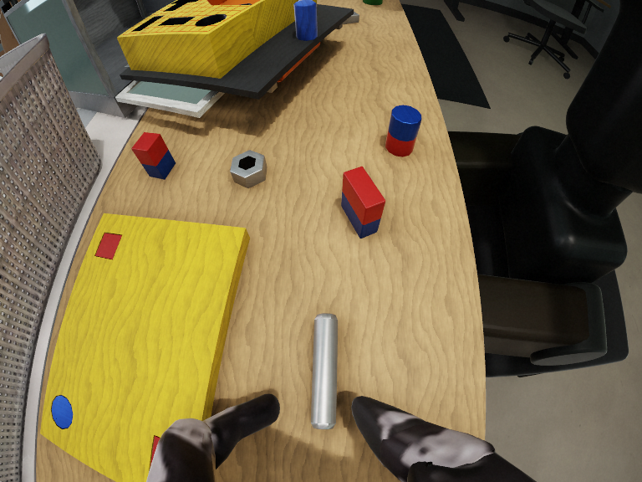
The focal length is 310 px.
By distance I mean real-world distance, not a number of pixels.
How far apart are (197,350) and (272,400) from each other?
0.178 ft

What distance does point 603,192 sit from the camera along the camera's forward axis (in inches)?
10.51

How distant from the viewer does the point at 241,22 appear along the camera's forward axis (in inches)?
6.84

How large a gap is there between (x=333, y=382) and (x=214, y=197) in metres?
0.135

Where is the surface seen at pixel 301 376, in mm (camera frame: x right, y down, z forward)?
(-10, 67, 142)

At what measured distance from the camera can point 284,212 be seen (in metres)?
0.186

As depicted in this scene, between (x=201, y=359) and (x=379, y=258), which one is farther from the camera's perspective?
(x=379, y=258)

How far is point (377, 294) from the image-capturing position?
0.161 m

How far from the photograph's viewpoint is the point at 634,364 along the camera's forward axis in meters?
0.731

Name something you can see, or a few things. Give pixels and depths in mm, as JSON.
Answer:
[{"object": "blue-red cylinder", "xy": [411, 122], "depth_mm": 179}, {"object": "yellow board", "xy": [130, 321], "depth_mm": 142}, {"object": "red-blue rectangular block", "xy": [356, 198], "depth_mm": 156}, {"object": "metal rod", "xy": [328, 336], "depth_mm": 140}, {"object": "red-blue square block", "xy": [158, 167], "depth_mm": 191}, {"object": "blue disc", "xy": [59, 416], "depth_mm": 113}]

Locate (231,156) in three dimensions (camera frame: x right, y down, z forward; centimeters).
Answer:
(-6.4, -6.0, 21.0)

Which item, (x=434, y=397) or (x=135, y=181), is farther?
(x=135, y=181)

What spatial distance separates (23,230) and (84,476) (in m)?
0.157

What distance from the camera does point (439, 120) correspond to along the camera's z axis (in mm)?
226

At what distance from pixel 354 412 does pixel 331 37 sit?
356 millimetres

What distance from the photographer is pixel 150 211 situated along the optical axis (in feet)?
0.625

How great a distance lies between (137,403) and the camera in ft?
0.400

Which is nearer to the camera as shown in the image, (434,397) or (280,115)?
(434,397)
